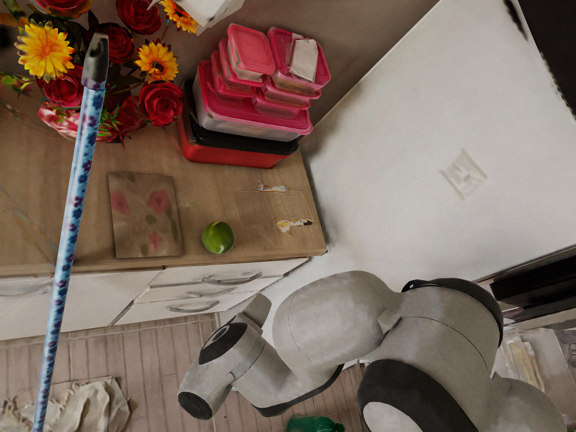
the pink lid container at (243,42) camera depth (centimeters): 80.6
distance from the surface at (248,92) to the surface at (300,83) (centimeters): 10.9
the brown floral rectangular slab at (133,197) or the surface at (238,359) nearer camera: surface at (238,359)
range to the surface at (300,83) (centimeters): 86.5
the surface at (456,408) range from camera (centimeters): 37.8
